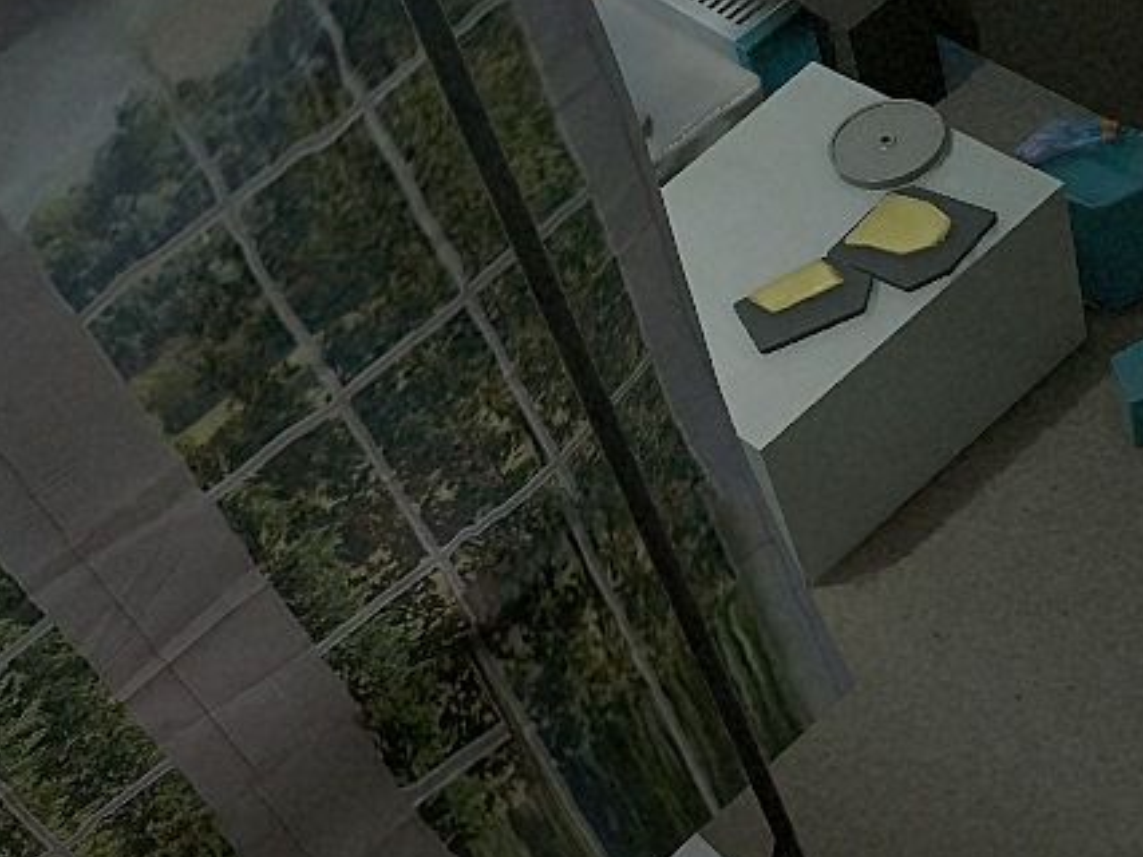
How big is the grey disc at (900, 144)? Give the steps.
Real span ≈ 16.0 cm
Edge pixels: (827, 144), (944, 144)
Apparent span = 944 - 827 = 117 px
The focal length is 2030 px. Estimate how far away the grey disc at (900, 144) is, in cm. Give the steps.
Distance from the camera = focal length * real span / apparent span = 2030 * 16.0 / 117 = 277.6 cm
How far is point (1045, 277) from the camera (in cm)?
270.2
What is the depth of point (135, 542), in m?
1.570
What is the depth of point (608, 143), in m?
1.628
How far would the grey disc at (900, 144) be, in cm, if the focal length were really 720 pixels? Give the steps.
Distance from the camera = focal length * real span / apparent span = 720 * 16.0 / 117 = 98.5 cm
